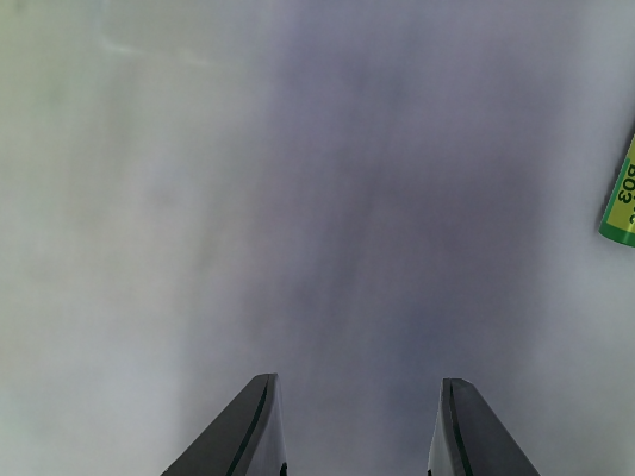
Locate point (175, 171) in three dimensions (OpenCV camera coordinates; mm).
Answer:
(-32, -15, 165)

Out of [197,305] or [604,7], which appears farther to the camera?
[197,305]

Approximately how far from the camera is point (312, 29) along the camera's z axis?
15.2 centimetres

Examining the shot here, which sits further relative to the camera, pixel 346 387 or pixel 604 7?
pixel 346 387

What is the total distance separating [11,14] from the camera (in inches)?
6.40

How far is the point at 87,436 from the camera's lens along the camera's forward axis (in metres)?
0.186

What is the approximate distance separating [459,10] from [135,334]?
10.7cm

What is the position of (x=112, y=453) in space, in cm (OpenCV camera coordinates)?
(-5.3, 5.6, 18.7)

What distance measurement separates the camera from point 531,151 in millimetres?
150

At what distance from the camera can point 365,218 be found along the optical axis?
0.524 ft

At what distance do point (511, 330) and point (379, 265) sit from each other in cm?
3.3

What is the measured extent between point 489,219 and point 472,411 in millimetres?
75

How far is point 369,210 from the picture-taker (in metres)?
0.159

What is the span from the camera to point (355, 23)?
0.492 feet

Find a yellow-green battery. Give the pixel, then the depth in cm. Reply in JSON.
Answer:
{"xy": [630, 218], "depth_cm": 14.0}

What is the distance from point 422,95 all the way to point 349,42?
1.9 cm

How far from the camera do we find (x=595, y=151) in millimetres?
148
